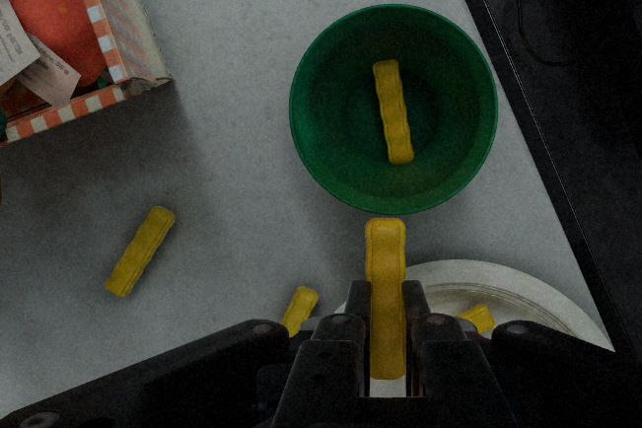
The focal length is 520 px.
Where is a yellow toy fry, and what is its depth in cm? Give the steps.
Location: (125, 272)
Edges: (113, 293), (166, 209)
Size in the image = sqrt((166 - 113)^2 + (293 - 209)^2) = 99 px
Physical size: about 5.2 cm
Distance from the camera = focal length * physical size / size in the image = 520 * 5.2 / 99 = 27.3 cm
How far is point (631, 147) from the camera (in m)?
1.015
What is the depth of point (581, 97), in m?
1.135
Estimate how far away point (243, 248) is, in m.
0.284
